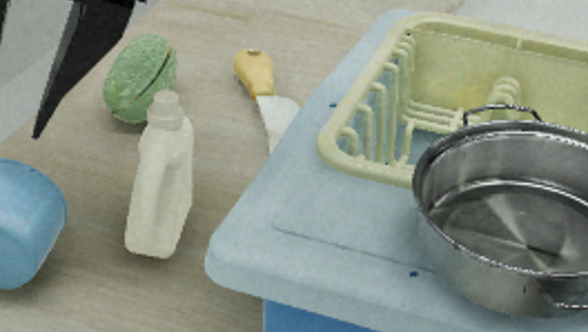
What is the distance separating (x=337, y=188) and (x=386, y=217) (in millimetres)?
30

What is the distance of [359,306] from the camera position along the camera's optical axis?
1.389 ft

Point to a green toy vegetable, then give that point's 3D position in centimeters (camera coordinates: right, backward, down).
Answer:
[148, 61], at (-9.3, -67.5, -6.7)

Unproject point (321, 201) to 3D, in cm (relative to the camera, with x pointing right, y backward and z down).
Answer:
(1.2, -46.3, 1.6)

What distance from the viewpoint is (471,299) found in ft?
1.350

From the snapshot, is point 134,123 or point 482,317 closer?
point 482,317

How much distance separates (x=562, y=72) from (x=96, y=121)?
293mm

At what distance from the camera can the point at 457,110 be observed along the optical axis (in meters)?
0.618

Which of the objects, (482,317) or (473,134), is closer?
(482,317)

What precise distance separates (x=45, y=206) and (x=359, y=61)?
0.187 meters

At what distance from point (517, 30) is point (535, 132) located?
0.168 metres

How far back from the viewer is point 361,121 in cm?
54.4

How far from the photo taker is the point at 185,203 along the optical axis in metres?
0.578

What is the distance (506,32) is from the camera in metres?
0.612

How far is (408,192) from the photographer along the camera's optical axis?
1.554 feet

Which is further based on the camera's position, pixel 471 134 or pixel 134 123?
pixel 134 123

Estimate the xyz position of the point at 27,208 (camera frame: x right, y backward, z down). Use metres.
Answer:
(-0.131, -0.518, 0.021)

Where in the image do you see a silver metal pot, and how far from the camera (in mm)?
(542, 203), 461 mm

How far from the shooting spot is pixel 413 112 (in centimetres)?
61.2
